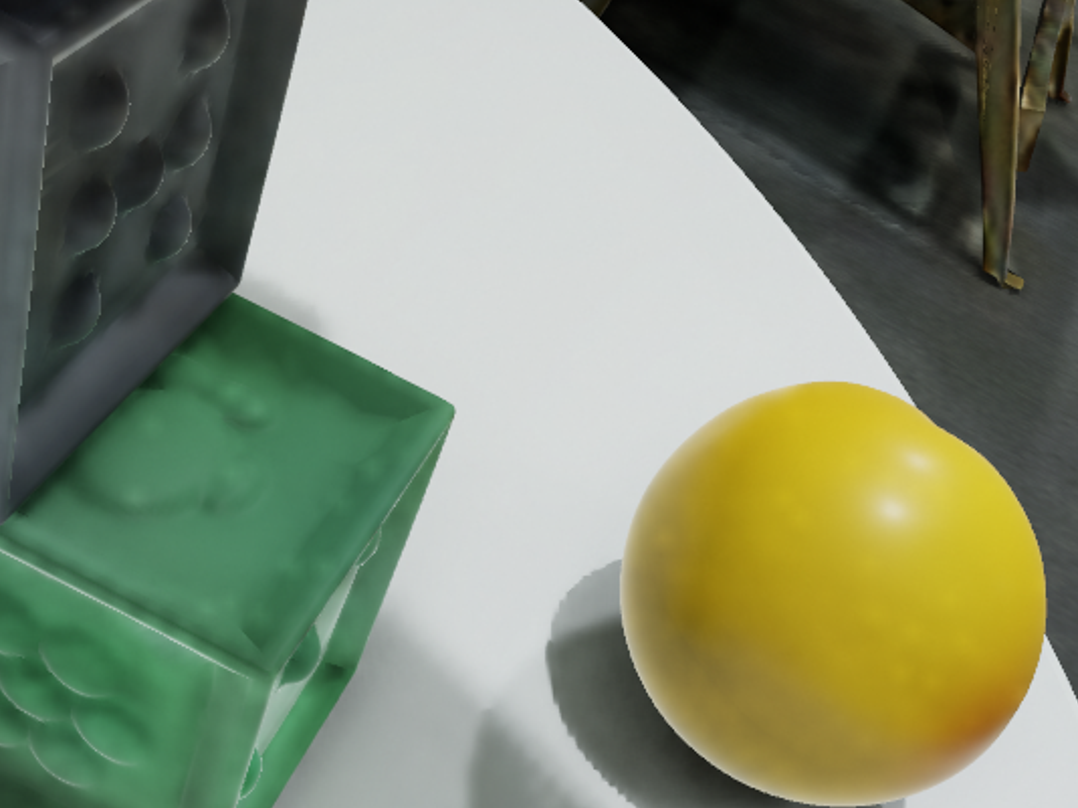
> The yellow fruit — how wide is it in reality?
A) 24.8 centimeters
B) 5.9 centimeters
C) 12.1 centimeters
B
